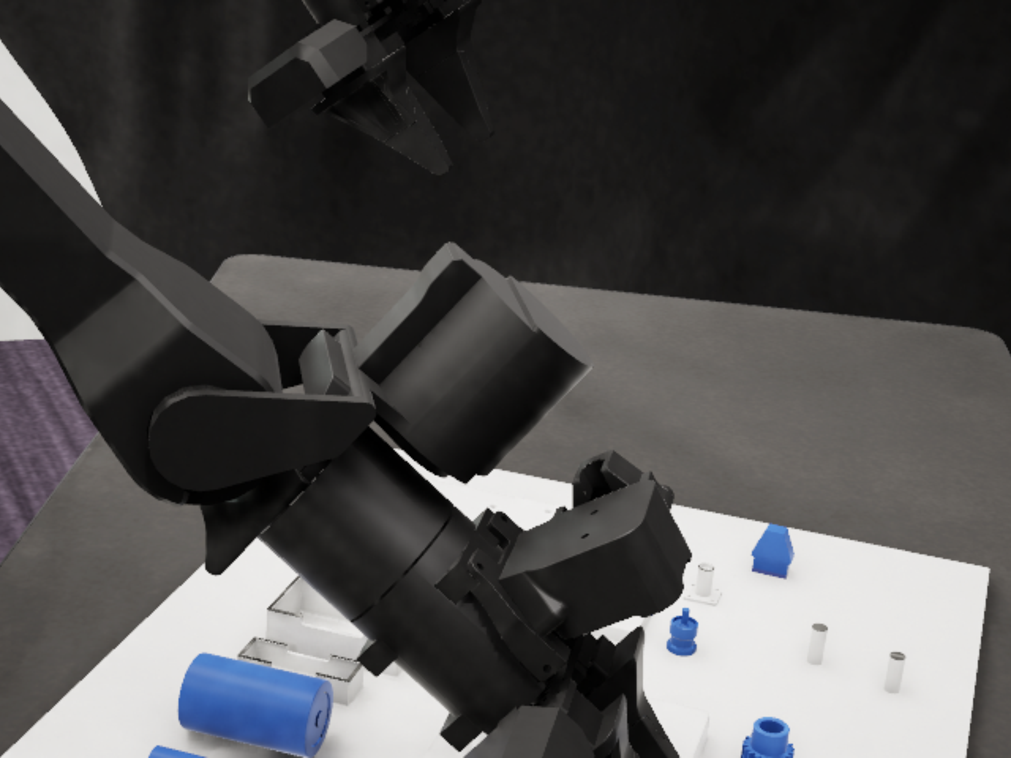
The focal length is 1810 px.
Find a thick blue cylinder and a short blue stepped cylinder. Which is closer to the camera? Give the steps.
Thick blue cylinder: pixel (215, 703), depth ≈ 75.8 cm
Short blue stepped cylinder: pixel (681, 634), depth ≈ 86.8 cm
Compare the depths: 75.8 < 86.8
Closer to the camera: thick blue cylinder
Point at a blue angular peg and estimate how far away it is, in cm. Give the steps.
Pixel: (779, 547)
Opposite edges: (767, 574), (779, 525)
Apparent size = sqrt((779 - 767)^2 + (574 - 525)^2) = 50 px
Physical size ≈ 2.8 cm
Distance = focal length * physical size / apparent size = 1810 * 2.8 / 50 = 101.4 cm
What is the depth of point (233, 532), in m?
0.643
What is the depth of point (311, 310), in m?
1.304
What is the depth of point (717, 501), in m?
1.060
